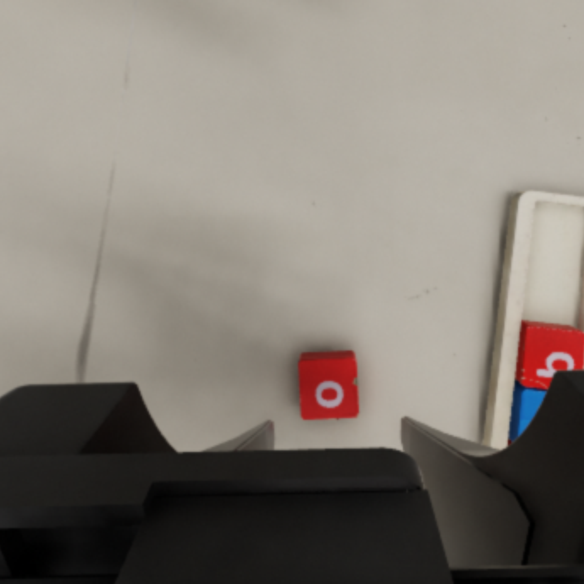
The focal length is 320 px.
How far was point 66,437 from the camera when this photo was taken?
0.050 meters

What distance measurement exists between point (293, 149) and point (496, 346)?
157 mm

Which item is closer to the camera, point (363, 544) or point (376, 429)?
point (363, 544)

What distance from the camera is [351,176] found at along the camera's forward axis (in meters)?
0.167

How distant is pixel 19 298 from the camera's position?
0.211 metres

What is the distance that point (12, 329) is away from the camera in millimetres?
217

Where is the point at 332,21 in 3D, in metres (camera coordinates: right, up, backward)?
(0.023, 0.157, -0.142)

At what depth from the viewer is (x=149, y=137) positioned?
0.572ft

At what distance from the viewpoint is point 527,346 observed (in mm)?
171

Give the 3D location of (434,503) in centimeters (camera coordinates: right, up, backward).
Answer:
(4.6, -5.8, -12.0)

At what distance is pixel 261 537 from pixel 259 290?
157 mm

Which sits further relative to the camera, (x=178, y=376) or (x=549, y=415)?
(x=178, y=376)

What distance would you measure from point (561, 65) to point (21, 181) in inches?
12.55

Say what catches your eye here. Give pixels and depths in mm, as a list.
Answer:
- off-white tray [552,232]: 160 mm

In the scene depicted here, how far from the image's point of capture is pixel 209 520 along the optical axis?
4.1 centimetres

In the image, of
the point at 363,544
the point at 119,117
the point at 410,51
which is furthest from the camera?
the point at 119,117

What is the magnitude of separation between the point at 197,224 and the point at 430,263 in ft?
0.444

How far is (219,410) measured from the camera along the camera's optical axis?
0.216m
